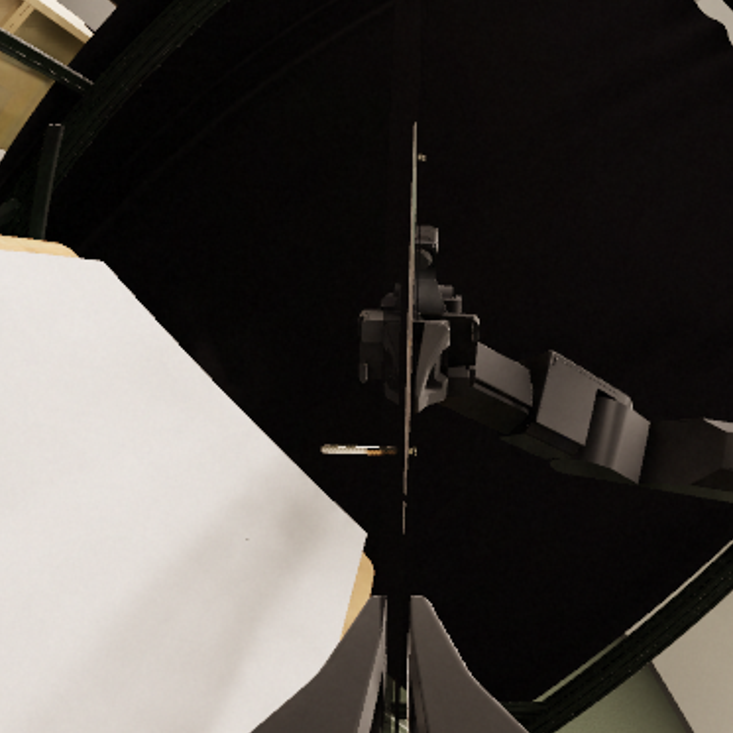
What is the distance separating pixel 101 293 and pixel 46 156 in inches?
34.73

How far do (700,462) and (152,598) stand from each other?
0.572 m

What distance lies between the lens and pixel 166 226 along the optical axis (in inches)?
58.36

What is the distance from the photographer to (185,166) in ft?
4.756

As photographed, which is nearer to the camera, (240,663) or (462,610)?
(240,663)

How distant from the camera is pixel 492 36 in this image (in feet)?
4.129

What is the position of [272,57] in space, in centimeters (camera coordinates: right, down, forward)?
(-28.9, -90.3, 141.2)

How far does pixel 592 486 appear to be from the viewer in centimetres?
137.9

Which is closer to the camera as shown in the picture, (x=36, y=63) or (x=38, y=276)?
(x=38, y=276)

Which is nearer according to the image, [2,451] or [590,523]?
[2,451]

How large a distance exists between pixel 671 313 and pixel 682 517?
0.597 meters

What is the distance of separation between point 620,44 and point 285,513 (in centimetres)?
145.8

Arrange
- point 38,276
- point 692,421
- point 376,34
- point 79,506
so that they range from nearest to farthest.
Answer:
point 79,506
point 38,276
point 692,421
point 376,34

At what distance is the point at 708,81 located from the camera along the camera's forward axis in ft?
3.820

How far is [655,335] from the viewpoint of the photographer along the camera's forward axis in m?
1.314

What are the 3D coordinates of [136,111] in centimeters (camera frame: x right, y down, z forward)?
(-72.2, -81.1, 148.9)

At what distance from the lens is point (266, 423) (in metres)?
1.549

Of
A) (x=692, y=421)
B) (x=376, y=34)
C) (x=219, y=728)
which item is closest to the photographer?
(x=219, y=728)

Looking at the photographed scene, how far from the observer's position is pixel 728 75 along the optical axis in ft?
3.781

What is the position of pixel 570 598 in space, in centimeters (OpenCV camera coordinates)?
(60.2, 67.8, 142.5)

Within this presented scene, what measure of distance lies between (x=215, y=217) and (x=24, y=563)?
133.3 centimetres

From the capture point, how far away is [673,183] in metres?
1.237

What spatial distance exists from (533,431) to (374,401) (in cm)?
91.2
